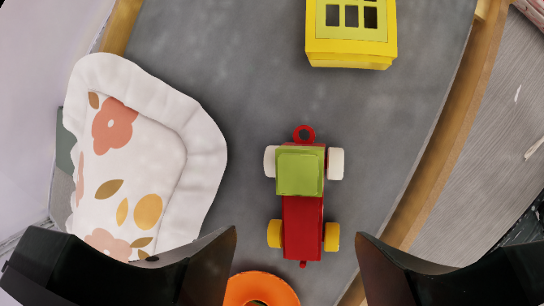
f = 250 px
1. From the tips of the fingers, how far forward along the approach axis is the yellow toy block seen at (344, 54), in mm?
~89mm.
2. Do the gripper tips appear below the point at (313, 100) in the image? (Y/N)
Y.
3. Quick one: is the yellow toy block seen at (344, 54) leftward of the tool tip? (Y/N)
N.
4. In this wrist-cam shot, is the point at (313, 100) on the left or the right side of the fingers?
Right.
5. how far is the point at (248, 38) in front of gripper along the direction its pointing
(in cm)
~14cm.
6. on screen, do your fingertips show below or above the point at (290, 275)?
Above.
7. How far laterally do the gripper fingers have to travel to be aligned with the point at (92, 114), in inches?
Left 8in.
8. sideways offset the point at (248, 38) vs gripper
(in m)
Left 0.05m.
